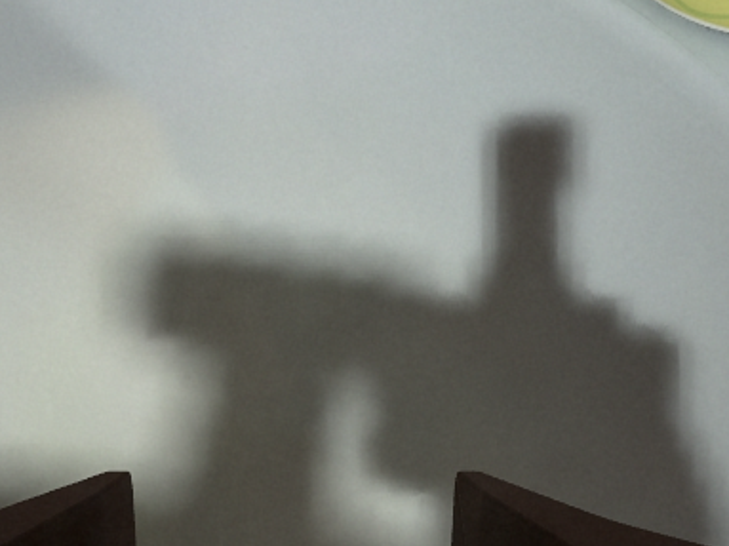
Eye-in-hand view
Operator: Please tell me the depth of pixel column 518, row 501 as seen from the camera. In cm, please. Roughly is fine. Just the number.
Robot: 9
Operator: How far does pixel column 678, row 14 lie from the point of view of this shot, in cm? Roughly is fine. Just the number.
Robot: 42
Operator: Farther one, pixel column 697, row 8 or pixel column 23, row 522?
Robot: pixel column 697, row 8
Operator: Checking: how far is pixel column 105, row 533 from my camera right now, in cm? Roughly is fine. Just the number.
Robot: 10
